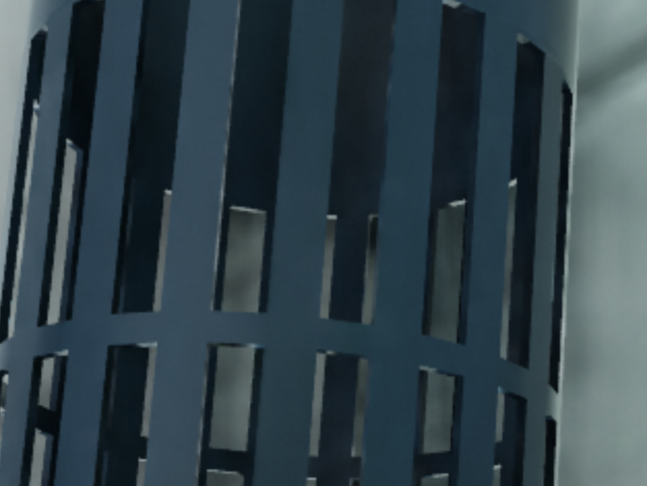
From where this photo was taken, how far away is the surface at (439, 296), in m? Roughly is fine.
0.19m

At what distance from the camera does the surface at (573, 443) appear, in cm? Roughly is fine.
18cm

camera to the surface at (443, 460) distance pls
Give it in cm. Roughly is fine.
17cm

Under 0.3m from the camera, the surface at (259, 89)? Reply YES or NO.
YES

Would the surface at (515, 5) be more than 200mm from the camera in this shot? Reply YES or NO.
NO

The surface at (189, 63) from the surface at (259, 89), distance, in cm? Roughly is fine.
7cm

